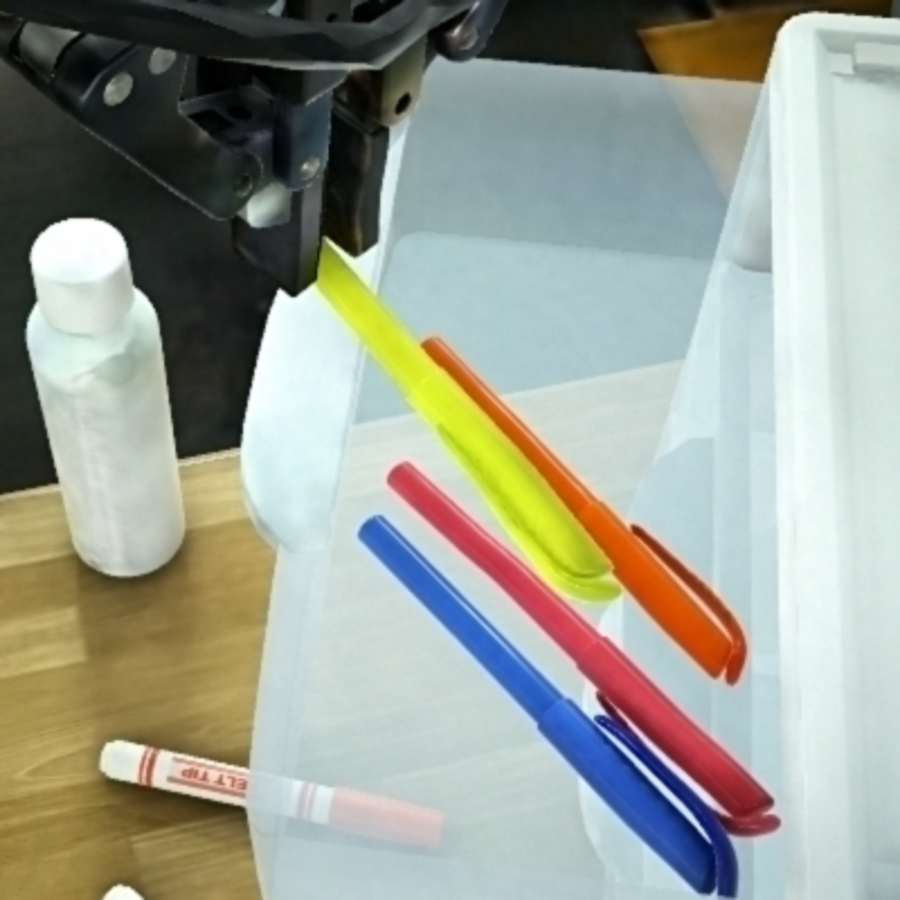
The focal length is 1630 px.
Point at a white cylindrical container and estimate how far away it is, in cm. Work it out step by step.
Position in the image: (129, 410)
Opposite edges: (49, 444), (170, 425)
Span in the image = sqrt((170 - 49)^2 + (444 - 425)^2) = 122 px
Real span: about 4.8 cm
Distance = focal length * real span / span in the image = 1630 * 4.8 / 122 = 64.1 cm
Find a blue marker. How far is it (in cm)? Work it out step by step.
Position in the image: (379, 529)
Opposite edges: (364, 524), (548, 708)
Span in the image = sqrt((548 - 364)^2 + (708 - 524)^2) = 260 px
Real span: about 7.2 cm
Distance = focal length * real span / span in the image = 1630 * 7.2 / 260 = 45.1 cm
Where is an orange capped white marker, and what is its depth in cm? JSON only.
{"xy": [133, 770], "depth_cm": 63.8}
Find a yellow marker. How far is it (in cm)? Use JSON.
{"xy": [340, 289], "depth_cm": 35.9}
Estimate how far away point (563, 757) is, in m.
0.41
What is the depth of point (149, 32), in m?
0.15
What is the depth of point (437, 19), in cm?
20.4
